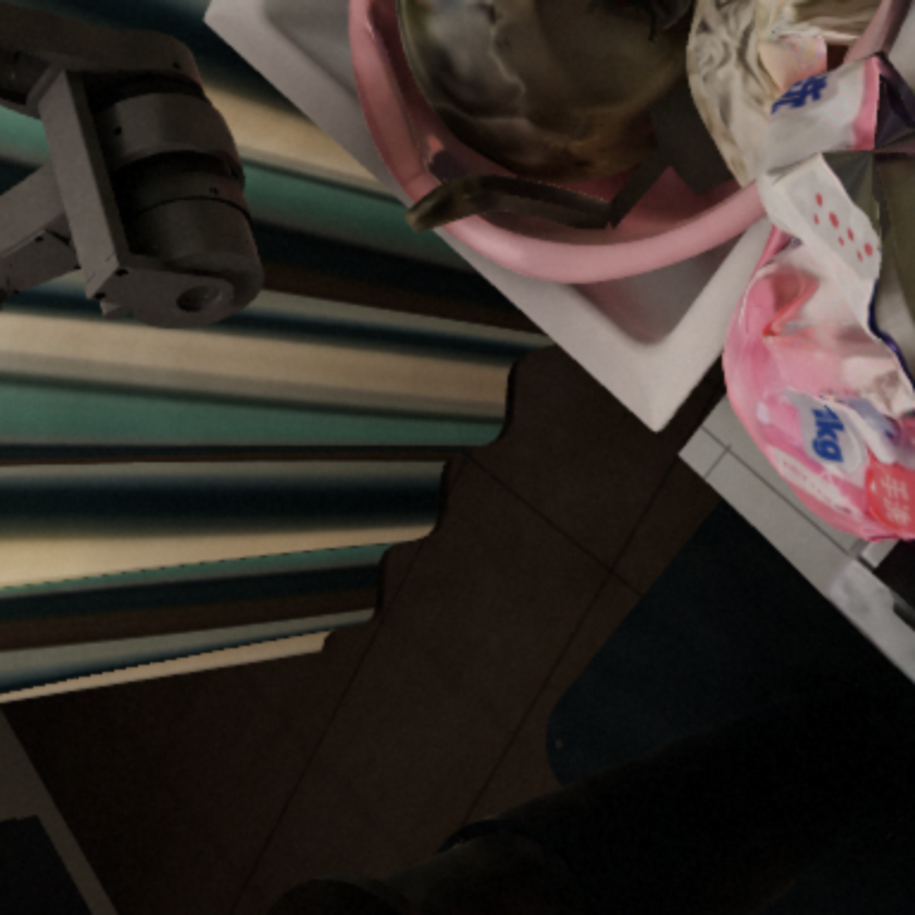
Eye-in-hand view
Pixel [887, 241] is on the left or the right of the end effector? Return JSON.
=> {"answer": "right"}
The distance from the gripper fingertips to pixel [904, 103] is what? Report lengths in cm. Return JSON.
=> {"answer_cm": 44.8}
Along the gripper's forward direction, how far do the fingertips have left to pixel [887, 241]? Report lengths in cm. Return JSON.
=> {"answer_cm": 35.3}
